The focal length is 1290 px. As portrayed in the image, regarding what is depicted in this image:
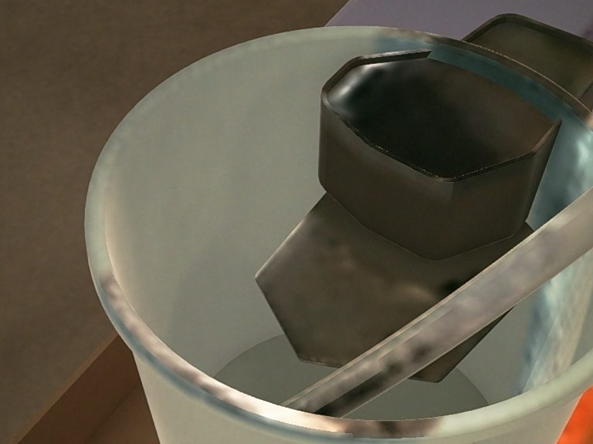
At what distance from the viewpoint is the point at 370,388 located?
0.48 metres

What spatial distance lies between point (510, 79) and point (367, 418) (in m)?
0.17

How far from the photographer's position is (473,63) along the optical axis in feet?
1.70

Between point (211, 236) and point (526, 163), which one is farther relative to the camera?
point (211, 236)

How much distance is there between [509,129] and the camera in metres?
0.50

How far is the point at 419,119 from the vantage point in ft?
1.66

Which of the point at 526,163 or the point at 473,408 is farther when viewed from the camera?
the point at 473,408

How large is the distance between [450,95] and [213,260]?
0.428 ft

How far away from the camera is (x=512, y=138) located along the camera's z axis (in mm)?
499

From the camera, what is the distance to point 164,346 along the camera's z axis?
16.14 inches

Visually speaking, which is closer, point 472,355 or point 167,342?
point 167,342

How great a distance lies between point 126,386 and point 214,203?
0.539 feet

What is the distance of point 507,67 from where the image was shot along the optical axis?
0.51m

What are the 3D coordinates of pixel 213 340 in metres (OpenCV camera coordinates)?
(-0.038, 0.055, 0.594)

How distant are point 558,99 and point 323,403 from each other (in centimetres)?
14.9

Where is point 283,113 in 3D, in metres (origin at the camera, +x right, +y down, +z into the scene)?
(-0.005, -0.046, 0.540)

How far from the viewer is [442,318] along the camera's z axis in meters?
0.46

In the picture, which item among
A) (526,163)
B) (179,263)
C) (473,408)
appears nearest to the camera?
(526,163)

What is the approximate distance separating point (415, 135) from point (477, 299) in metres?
0.08

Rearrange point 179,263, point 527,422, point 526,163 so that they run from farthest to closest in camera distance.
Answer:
point 179,263, point 526,163, point 527,422

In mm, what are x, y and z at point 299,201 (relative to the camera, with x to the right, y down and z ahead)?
(1, -9, 574)

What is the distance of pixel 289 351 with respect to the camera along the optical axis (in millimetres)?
613
